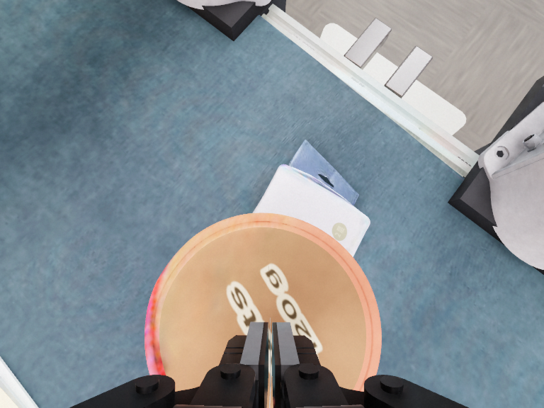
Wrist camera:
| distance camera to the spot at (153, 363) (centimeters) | 14 |
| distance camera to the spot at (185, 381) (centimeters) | 14 |
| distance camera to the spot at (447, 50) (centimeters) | 122 |
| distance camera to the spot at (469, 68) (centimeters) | 121 |
